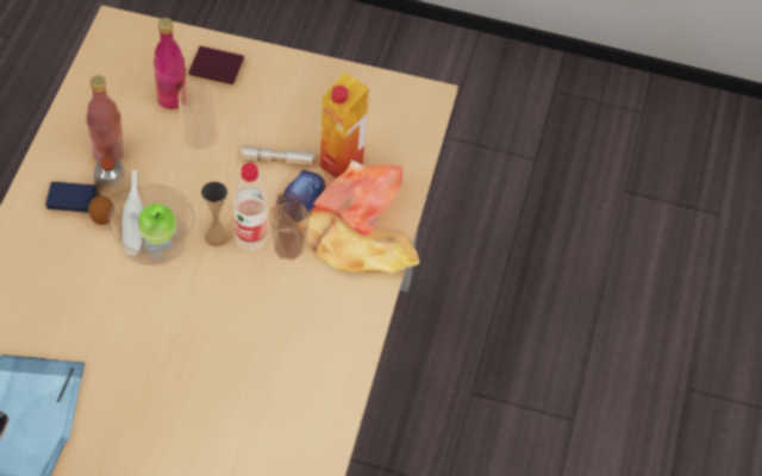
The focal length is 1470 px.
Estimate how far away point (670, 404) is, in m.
3.529
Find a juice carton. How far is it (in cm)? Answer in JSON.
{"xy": [335, 112], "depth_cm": 280.8}
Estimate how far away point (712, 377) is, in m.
3.578
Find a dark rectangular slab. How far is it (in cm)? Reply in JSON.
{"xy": [205, 56], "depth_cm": 311.9}
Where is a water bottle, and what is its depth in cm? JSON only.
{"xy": [256, 213], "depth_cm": 274.7}
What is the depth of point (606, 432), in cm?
347.5
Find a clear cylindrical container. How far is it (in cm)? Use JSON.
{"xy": [192, 100], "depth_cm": 296.7}
